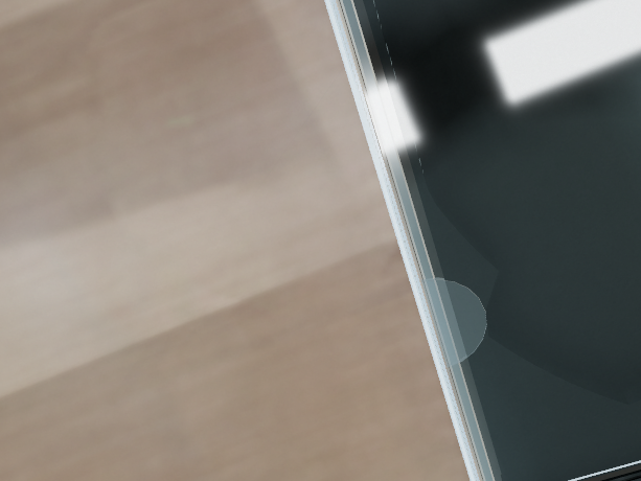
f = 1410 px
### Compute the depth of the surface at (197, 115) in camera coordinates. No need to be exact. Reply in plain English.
Its depth is about 17 cm.

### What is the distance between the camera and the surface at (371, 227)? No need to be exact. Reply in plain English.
Its depth is about 18 cm.

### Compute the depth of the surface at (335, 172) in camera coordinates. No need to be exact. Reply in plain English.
I'd estimate 18 cm.

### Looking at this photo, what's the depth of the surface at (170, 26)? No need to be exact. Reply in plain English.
Looks like 17 cm.

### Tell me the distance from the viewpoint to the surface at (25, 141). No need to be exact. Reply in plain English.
It's roughly 17 cm from the lens.

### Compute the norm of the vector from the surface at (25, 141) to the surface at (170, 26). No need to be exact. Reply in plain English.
approx 2 cm

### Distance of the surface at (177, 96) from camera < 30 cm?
Yep.

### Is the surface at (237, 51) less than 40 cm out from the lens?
Yep.

